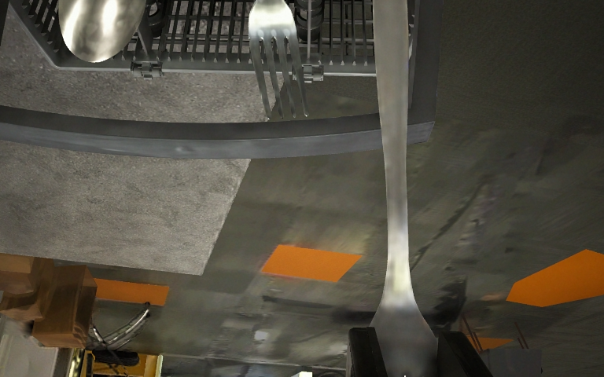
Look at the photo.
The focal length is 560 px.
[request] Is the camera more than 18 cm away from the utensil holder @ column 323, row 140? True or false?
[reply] true
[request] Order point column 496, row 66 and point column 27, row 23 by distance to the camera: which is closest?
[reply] point column 27, row 23
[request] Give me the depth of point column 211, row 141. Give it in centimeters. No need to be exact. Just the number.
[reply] 23
